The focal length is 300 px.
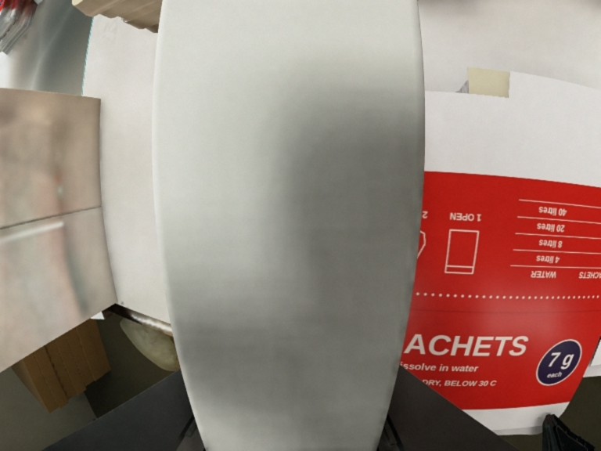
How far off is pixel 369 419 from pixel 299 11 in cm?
5.1

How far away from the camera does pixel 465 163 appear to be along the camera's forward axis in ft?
0.48

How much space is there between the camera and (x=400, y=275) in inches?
1.18

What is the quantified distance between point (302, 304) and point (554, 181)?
0.18 meters

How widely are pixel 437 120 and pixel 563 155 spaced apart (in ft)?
0.28

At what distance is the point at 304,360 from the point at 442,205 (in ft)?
0.49

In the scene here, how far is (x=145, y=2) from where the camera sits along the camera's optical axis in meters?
0.17

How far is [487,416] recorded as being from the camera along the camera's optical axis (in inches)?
6.58

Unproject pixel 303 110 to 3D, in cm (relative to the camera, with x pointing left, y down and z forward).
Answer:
(0.0, -1.1, 2.7)

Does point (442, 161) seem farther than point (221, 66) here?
Yes

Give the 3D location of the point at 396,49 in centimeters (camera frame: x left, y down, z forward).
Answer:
(-1.0, -1.8, 2.5)

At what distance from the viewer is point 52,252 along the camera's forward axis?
0.27 metres

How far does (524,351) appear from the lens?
152 millimetres

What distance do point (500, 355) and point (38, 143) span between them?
0.49m

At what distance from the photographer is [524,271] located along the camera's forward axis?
145mm

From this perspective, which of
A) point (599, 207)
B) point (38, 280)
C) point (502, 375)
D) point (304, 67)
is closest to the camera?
point (304, 67)

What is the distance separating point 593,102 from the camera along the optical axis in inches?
4.27

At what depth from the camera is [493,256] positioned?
151 mm

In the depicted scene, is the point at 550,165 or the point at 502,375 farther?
the point at 502,375

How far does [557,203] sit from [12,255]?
484 millimetres

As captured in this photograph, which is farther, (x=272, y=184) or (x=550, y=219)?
(x=550, y=219)

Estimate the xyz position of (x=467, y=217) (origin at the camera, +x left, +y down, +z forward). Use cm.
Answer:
(-9.7, -0.5, 15.2)

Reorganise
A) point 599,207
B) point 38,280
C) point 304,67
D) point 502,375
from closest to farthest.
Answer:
point 304,67 < point 599,207 < point 502,375 < point 38,280
